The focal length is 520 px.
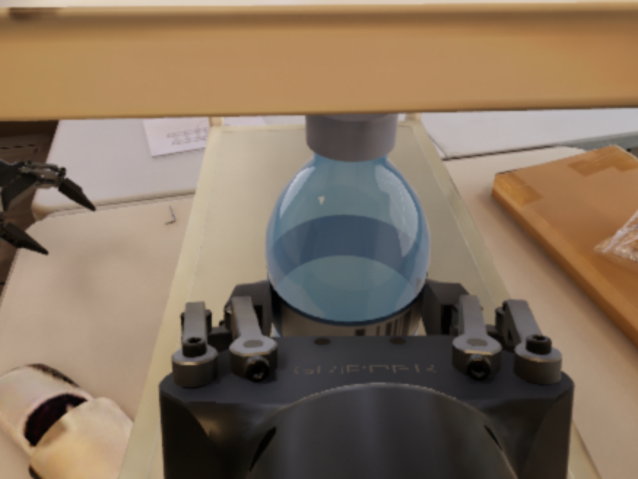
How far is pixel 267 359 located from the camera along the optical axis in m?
0.119

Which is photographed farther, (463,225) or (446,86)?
(463,225)

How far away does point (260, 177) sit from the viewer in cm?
52.4

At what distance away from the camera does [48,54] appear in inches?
2.77

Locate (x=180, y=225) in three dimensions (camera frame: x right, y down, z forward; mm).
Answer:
(-267, -28, 1008)

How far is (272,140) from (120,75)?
521 millimetres

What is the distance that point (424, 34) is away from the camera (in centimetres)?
7.1

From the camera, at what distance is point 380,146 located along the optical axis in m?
0.161

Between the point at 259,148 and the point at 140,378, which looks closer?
the point at 259,148

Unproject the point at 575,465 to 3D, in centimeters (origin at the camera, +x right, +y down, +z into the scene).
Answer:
(13.7, 12.0, 28.2)

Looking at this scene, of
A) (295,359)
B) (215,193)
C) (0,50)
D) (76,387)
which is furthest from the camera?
(76,387)

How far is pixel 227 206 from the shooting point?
1.587 feet

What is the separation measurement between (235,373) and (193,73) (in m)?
0.071

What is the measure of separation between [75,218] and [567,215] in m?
0.929

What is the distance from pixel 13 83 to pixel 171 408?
2.78 inches

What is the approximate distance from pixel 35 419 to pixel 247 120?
0.898 metres

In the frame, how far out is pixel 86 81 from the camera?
0.073 meters

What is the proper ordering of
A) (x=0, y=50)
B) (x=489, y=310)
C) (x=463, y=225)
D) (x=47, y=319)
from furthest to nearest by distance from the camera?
(x=47, y=319), (x=463, y=225), (x=489, y=310), (x=0, y=50)

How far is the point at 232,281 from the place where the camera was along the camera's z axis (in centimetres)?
40.3

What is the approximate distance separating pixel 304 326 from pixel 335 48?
0.438ft

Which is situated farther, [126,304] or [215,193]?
[126,304]

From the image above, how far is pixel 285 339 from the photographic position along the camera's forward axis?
0.141 m

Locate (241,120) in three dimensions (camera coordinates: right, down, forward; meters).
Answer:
(-0.203, -0.313, 1.356)
